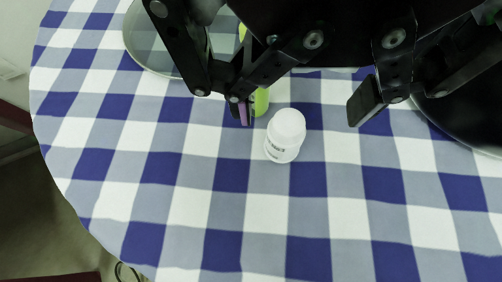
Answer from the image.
Measured left/right from the fingertips, the white bottle at (284, 143) sits 0.6 cm to the left.
Measured left/right from the fingertips, point (481, 185) sits 21.8 cm to the right.
Measured left/right from the fingertips, point (281, 123) sits 1.0 cm to the left.
